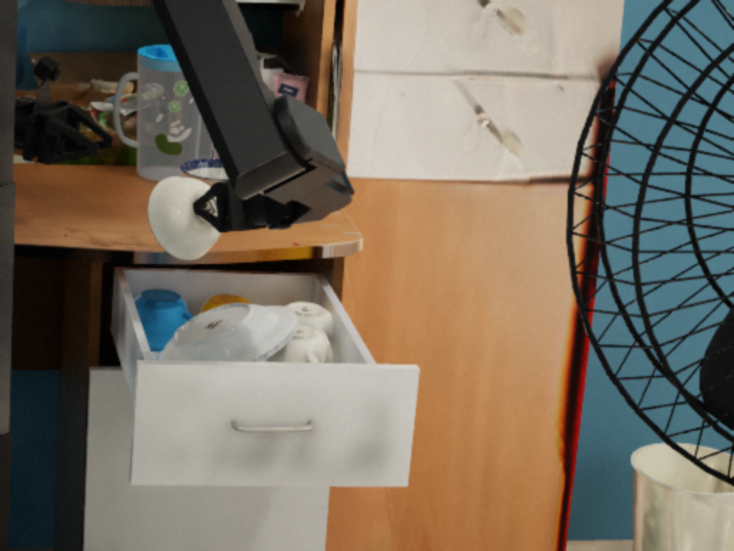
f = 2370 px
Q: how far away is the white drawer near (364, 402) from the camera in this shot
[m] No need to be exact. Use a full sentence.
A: The distance between the lens and the white drawer near (364, 402) is 3.1 m.
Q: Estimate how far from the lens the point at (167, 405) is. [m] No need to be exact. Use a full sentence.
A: The point at (167, 405) has a depth from the camera of 3.0 m.
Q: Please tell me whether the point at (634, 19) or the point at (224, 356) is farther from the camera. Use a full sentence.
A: Given the point at (634, 19) and the point at (224, 356), the farther one from the lens is the point at (634, 19).
